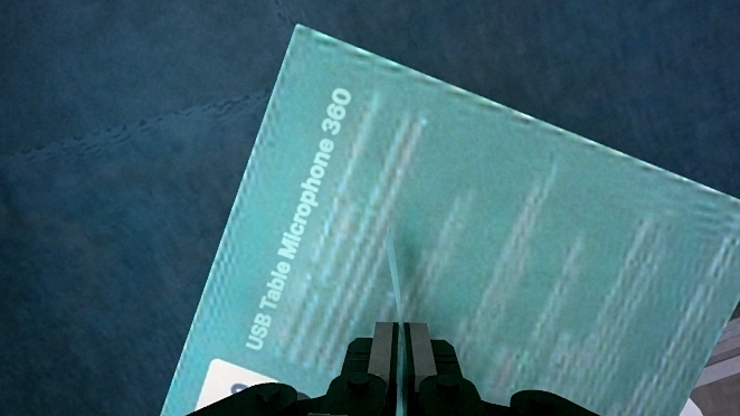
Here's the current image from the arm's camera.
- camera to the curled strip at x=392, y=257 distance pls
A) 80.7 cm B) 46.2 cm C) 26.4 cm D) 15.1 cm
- D
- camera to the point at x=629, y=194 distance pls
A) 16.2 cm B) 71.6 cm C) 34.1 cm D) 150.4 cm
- A
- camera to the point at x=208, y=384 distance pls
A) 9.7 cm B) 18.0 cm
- B
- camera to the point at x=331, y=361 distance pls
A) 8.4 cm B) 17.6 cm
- B
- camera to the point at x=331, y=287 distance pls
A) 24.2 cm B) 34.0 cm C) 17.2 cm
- C
